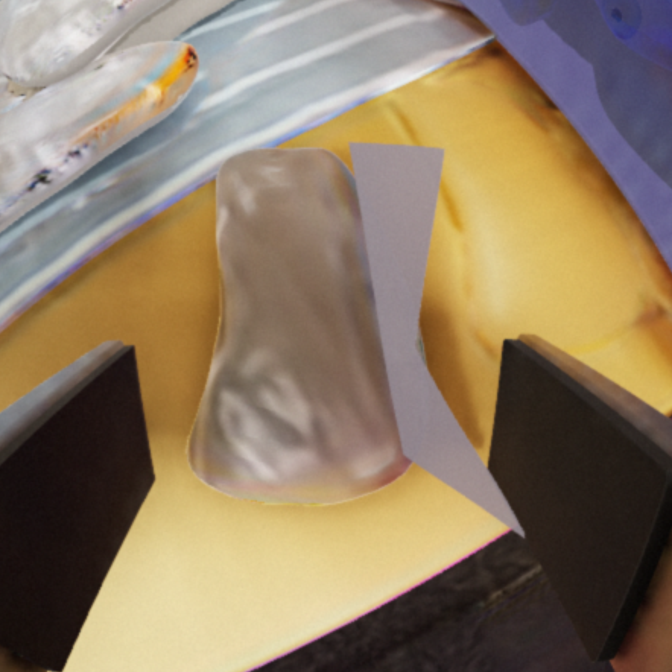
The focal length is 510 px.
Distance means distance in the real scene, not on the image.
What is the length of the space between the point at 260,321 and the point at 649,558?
0.275 feet

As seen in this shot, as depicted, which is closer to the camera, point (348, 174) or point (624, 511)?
point (624, 511)

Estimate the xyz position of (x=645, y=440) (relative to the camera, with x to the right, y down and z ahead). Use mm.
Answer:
(35, 10, 48)

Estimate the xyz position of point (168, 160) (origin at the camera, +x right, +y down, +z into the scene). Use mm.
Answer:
(-43, -47, 123)

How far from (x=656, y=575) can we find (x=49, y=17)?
0.534 ft

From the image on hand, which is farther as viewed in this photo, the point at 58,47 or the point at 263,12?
the point at 263,12

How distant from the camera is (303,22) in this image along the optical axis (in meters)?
0.141

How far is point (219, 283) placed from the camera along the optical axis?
0.115 m

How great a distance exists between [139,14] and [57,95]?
3.0 centimetres

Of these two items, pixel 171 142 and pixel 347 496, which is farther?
pixel 171 142

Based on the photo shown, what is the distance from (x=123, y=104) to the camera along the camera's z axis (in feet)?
0.357

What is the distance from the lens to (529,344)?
8.5 cm

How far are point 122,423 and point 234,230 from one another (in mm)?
52

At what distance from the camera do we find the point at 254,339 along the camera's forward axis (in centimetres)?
10.5

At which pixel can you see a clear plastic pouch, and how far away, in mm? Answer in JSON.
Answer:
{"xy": [344, 345], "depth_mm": 104}

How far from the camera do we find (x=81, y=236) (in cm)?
11.7

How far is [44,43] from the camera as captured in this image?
98mm

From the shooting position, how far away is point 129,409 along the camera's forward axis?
83 millimetres
